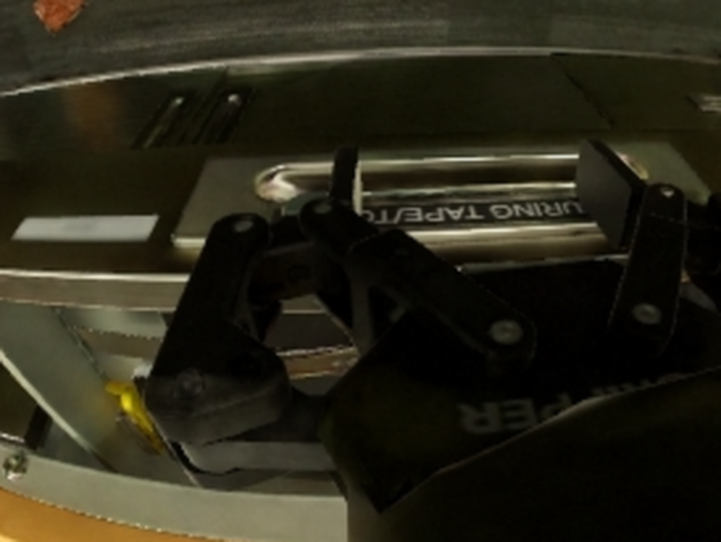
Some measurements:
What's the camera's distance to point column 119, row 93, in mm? 727 mm.
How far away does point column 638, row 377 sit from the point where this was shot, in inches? 2.8 in.
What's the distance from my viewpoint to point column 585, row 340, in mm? 78 mm.
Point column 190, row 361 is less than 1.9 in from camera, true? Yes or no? No.
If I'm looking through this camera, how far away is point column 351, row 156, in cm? 14.2 cm.
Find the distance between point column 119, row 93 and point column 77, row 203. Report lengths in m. 0.680 m.
